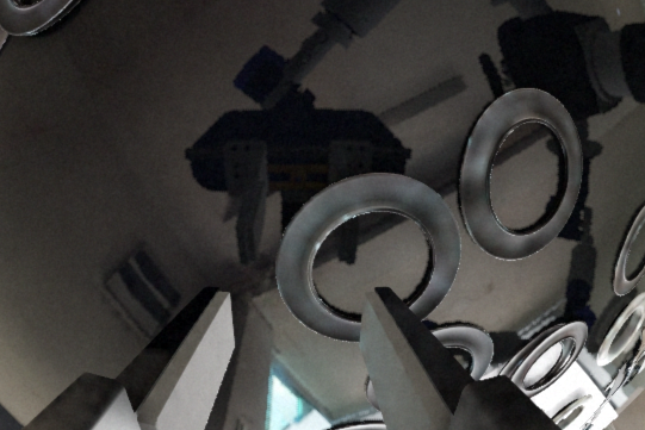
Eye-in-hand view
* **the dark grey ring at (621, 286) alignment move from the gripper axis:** right: 0.205 m, down: 0.018 m
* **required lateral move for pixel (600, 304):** right
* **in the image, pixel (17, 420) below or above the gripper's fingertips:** below
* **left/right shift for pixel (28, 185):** left: 0.113 m
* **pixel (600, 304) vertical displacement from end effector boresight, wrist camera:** down: 0.029 m
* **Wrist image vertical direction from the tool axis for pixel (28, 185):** up
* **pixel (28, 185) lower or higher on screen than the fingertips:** higher
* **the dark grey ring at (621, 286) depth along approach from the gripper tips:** 0.028 m
